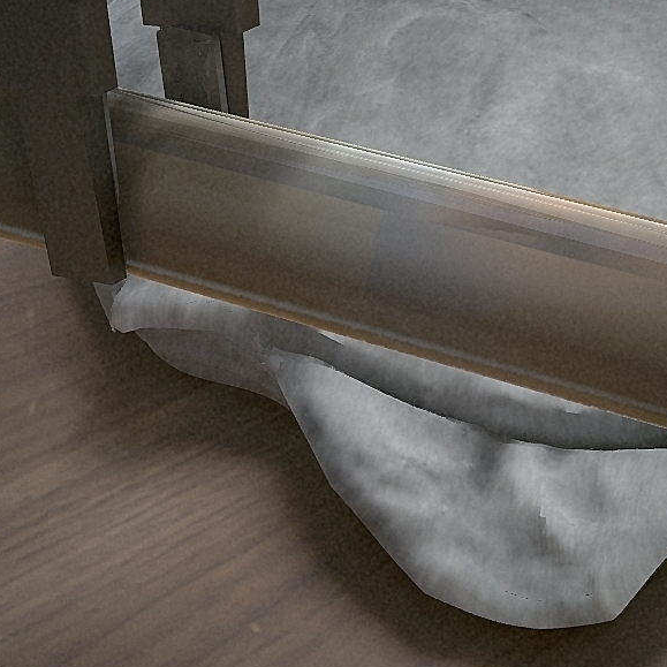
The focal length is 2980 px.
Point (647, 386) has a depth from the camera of 52 cm.
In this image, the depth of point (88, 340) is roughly 82 cm.
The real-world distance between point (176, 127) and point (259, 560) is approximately 20 cm.
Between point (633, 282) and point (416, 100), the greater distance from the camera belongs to point (416, 100).
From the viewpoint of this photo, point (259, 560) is 76 cm away.
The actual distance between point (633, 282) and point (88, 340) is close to 32 cm.
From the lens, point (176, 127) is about 58 cm away.
